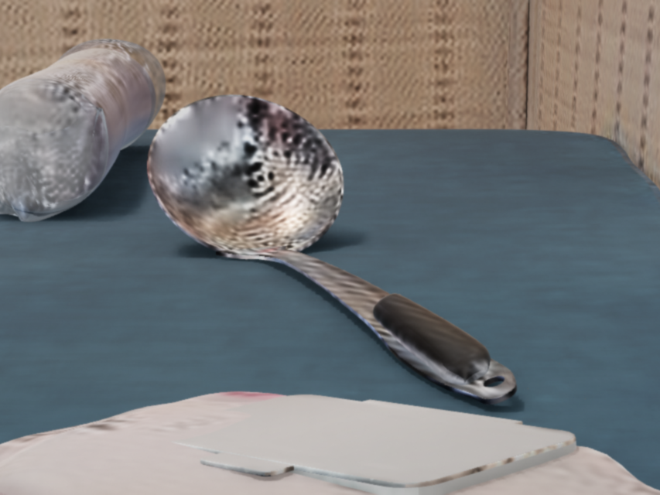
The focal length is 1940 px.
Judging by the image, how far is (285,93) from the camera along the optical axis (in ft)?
4.05

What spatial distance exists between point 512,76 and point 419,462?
0.98m

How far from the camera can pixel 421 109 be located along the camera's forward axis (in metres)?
1.28

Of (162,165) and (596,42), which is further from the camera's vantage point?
(596,42)

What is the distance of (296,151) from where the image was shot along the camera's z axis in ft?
2.45

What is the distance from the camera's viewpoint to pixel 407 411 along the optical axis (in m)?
0.40

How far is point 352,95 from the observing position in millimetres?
1258

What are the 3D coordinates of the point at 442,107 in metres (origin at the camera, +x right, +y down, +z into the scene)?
(0.075, -0.093, 1.292)

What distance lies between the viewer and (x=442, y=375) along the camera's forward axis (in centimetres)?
52.4

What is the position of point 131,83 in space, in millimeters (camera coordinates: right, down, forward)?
(-95, -78, 929)

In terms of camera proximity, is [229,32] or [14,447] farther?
[229,32]

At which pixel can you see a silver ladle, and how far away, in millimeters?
(278, 197), 740 millimeters

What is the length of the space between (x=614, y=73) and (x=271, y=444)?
2.206 ft

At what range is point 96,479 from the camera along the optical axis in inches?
14.37

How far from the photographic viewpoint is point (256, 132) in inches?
29.41

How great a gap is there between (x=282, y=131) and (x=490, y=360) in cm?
24.2

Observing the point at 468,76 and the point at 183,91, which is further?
the point at 468,76

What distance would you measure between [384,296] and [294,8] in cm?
66.8
